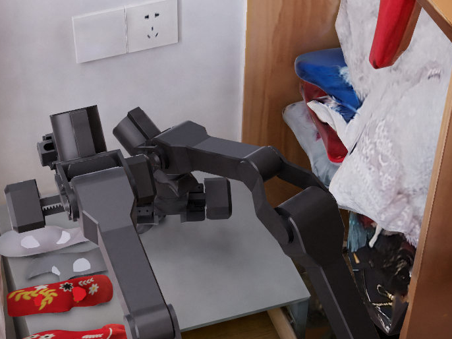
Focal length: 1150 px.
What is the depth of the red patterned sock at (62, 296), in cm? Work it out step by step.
Real span ≈ 16.4 cm
Edges: (7, 307), (112, 287)
Apparent span = √((112 - 7)² + (307 - 287)²) = 107 px
Distance = focal length × real span / apparent span = 1150 × 16.4 / 107 = 176.3 cm
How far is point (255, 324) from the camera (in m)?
1.869
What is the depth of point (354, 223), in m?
1.714
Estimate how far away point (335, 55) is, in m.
1.803
